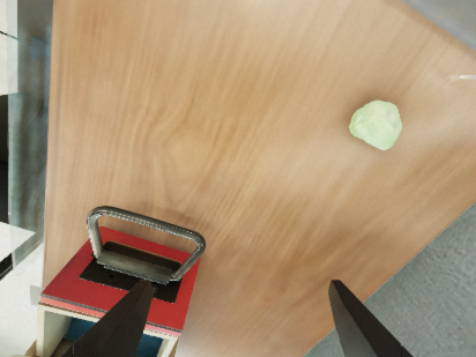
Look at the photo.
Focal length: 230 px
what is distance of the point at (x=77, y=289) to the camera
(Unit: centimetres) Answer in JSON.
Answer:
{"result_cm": 19.2}
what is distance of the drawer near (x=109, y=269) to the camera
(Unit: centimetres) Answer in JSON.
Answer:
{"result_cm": 21.4}
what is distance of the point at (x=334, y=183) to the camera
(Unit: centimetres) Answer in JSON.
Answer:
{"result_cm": 22.5}
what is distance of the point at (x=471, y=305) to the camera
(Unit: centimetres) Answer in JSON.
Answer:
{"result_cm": 21.3}
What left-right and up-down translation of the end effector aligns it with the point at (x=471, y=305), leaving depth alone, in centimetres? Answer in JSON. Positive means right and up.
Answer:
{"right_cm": 20.8, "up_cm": -10.1}
